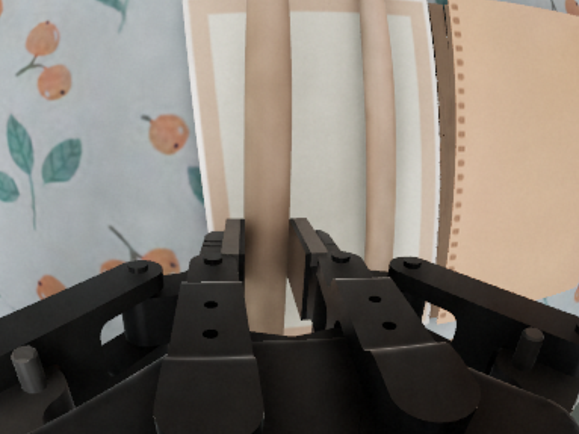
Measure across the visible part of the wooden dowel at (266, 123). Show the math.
True span ≈ 1.6 cm
Endpoints: (243, 123), (291, 123)
Span in the image = 291 - 243 = 48 px
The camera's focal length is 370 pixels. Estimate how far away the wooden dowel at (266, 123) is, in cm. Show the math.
Depth = focal length · true span / span in the image = 370 · 1.6 / 48 = 12.3 cm
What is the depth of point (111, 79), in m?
0.198
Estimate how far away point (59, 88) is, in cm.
19.8
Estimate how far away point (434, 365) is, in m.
0.039
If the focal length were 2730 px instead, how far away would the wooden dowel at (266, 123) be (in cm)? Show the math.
Depth = focal length · true span / span in the image = 2730 · 1.6 / 48 = 91.0 cm
